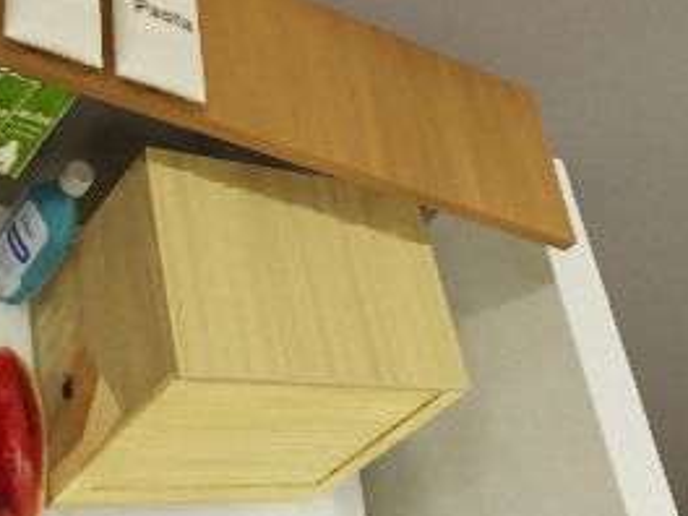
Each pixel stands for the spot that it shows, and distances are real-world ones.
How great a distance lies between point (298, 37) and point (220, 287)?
0.35m

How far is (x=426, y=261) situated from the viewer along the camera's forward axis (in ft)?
5.16

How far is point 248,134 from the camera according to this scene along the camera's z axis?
4.367ft

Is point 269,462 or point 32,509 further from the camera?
point 269,462

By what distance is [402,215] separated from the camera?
5.250 feet

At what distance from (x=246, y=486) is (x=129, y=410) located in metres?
0.33

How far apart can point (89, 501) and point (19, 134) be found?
1.532 ft

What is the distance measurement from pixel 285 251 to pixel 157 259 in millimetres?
178

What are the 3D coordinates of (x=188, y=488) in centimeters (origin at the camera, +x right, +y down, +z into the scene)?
(-20.1, 29.8, 152.3)

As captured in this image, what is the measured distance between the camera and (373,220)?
155.8 cm

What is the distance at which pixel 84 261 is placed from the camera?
4.831 feet

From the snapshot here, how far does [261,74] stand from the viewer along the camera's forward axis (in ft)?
4.60

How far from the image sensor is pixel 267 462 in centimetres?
153.1

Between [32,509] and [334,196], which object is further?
[334,196]

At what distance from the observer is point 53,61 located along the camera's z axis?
47.71 inches

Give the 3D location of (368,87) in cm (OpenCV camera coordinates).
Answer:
(3.0, -21.3, 151.6)

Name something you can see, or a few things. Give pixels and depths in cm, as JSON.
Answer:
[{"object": "wooden box", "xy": [228, 319], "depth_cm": 131.1}, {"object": "red watermelon slice", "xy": [3, 499], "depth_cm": 132.3}]

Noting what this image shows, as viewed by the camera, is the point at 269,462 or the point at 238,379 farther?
the point at 269,462
